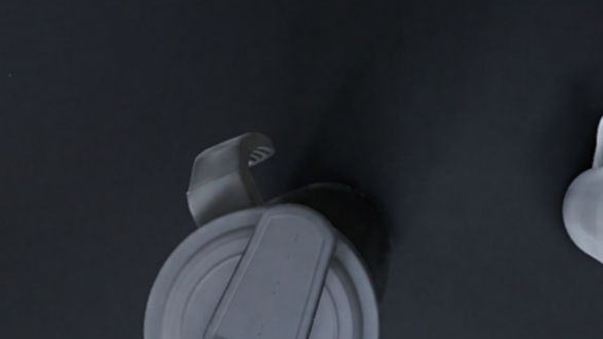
How much distance lies between point (112, 84) and point (6, 18), point to point (cm)? Round it. Write numbers in words. Answer: ten centimetres
How much distance lies between point (30, 59) and point (516, 0), point to point (cm)? Round it. Write numbers in words. Answer: thirty-nine centimetres
How much distance lies between point (260, 284) and point (74, 224), point to point (cm)? Round it. Write numbers in words. Answer: thirty-one centimetres
